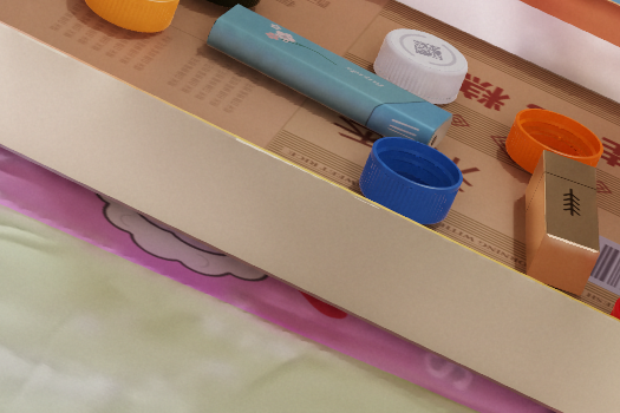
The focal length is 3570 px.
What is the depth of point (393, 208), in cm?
110.7
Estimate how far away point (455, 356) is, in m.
1.04
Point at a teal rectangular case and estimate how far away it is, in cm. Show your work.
Location: (358, 100)
Opposite edges: (216, 21), (442, 138)
Span in the image = sqrt((442 - 216)^2 + (138 - 21)^2) = 254 px
Physical span ≈ 8.3 cm
Distance = focal length * physical span / span in the image = 3570 * 8.3 / 254 = 116.7 cm
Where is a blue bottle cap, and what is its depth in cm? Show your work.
Location: (430, 187)
Opposite edges: (367, 158), (454, 199)
Span in the image = sqrt((454 - 367)^2 + (199 - 158)^2) = 96 px
Physical span ≈ 3.0 cm
Distance = focal length * physical span / span in the image = 3570 * 3.0 / 96 = 111.6 cm
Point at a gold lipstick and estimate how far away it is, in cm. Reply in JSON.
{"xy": [563, 191], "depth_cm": 112.8}
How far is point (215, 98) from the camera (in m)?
1.14
